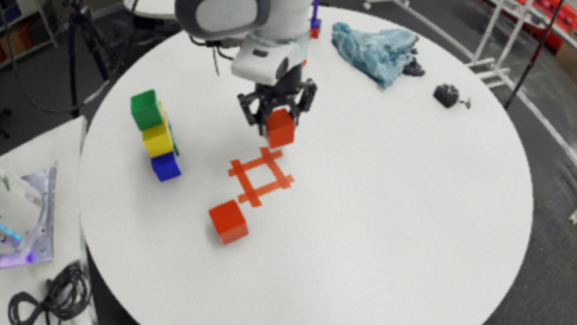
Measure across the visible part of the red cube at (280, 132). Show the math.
Real size ~ 7.2 cm
Endpoints: (279, 146), (282, 108)
Size in the image = sqrt((282 - 279)**2 + (146 - 108)**2) = 38 px
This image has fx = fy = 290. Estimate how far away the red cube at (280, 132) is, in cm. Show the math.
Distance from the camera = focal length * real size / size in the image = 290 * 7.2 / 38 = 54.9 cm
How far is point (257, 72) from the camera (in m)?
0.35
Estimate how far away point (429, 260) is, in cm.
47.1
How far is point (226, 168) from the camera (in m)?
0.57
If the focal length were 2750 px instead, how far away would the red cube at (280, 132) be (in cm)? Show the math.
Distance from the camera = focal length * real size / size in the image = 2750 * 7.2 / 38 = 521.1 cm
